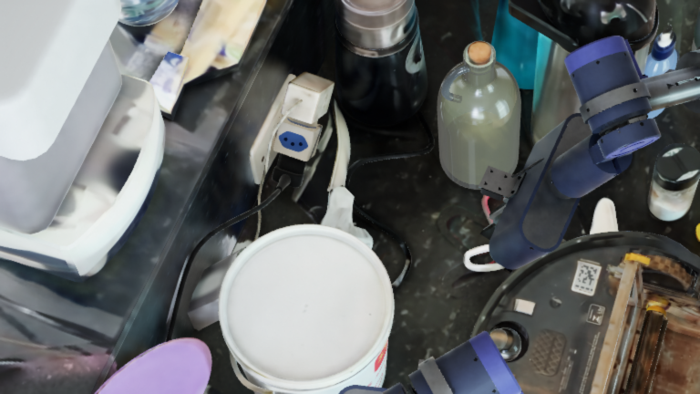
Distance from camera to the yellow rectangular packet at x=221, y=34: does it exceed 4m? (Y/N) N
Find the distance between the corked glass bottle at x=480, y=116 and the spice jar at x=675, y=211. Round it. ~0.3m
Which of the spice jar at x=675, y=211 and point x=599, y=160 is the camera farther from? the spice jar at x=675, y=211
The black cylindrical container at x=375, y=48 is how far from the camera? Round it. ~1.9m
